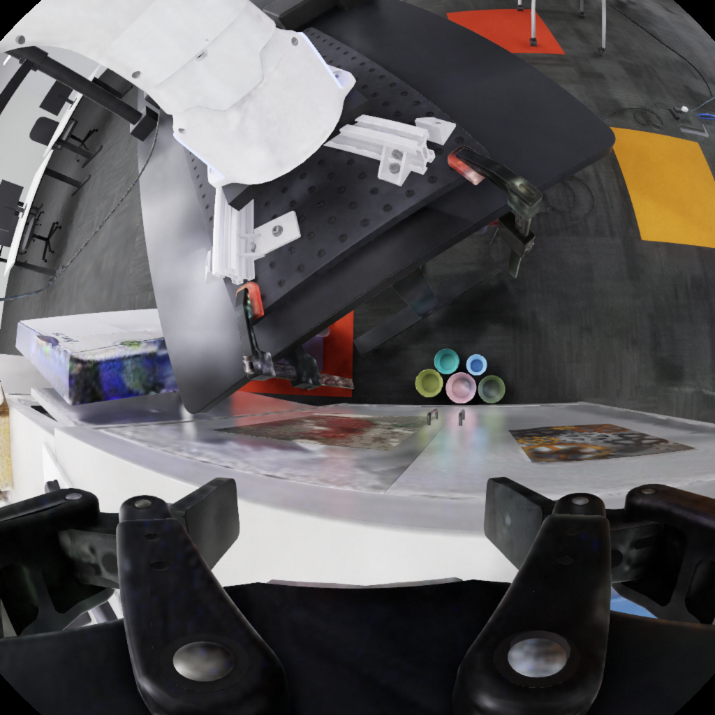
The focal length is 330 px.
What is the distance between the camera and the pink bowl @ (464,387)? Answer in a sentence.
It's about 113.2cm away.
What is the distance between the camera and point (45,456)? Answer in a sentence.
It's about 32.6cm away.
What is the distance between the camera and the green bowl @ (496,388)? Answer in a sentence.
It's about 108.9cm away.
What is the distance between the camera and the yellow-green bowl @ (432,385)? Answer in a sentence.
It's about 117.5cm away.
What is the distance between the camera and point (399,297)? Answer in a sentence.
It's about 125.0cm away.
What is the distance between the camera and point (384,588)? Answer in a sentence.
It's about 3.8cm away.
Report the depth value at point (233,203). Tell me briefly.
Estimated at 28.8cm.
